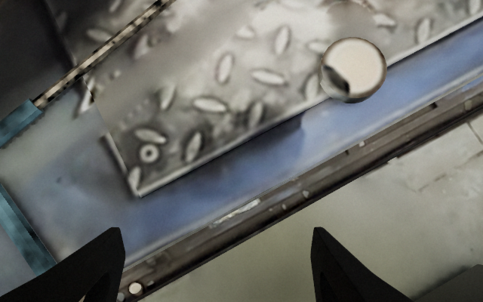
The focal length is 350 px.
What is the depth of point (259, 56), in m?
0.249
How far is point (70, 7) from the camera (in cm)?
25.9
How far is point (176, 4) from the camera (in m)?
0.258
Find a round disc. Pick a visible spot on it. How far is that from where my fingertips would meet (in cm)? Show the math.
Where the fingertips would meet: at (217, 240), depth ~ 12.3 cm
Round disc: at (356, 72), depth ~ 23.2 cm
Forward = object depth - fingertip depth = 23.2 - 12.3 = 10.9 cm
Right of the fingertips ~ 8.5 cm
Down from the fingertips ~ -8.3 cm
Distance = sqrt(forward**2 + right**2 + down**2) = sqrt(10.9**2 + 8.5**2 + (-8.3)**2) = 16.1 cm
